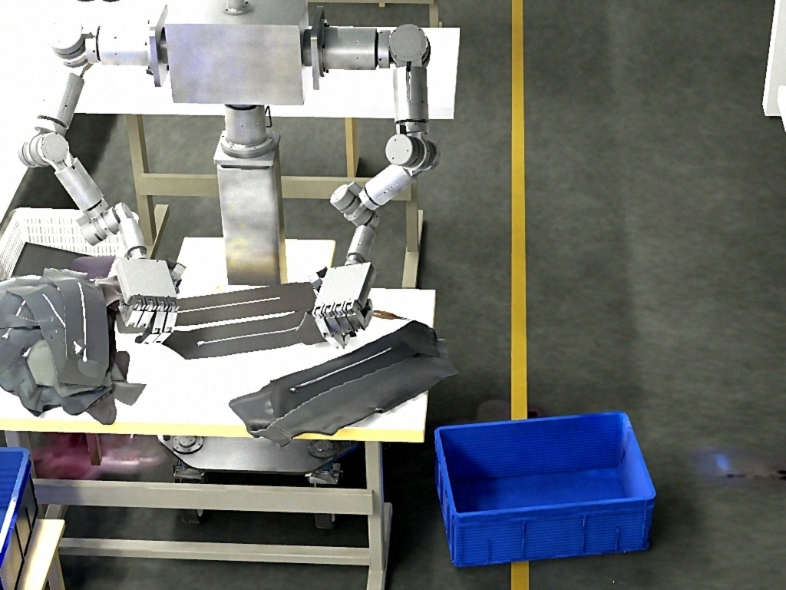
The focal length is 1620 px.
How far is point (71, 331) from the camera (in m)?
3.90
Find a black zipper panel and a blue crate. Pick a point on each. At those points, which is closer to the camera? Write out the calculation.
Black zipper panel: at (298, 323), depth: about 402.6 cm
Blue crate: at (537, 501), depth: about 456.2 cm
Comparison: 402.6 < 456.2
Answer: black zipper panel
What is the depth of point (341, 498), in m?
4.12
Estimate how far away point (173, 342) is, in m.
3.97
